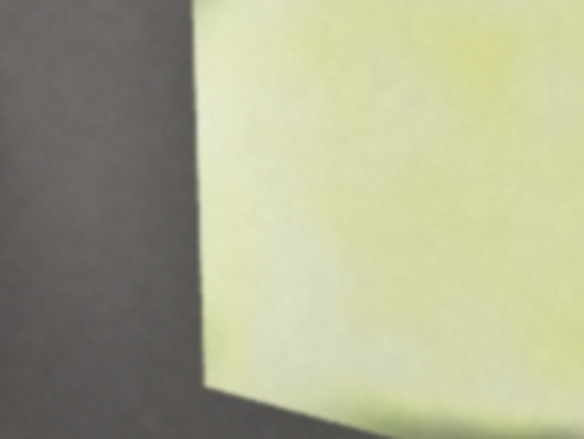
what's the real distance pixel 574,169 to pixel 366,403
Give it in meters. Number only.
0.013
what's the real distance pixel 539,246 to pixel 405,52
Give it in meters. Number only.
0.009
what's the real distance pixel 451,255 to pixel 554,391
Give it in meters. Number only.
0.007
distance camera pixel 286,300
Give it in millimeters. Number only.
82
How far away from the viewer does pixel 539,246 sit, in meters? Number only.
0.079
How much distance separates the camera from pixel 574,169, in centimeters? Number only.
7.7
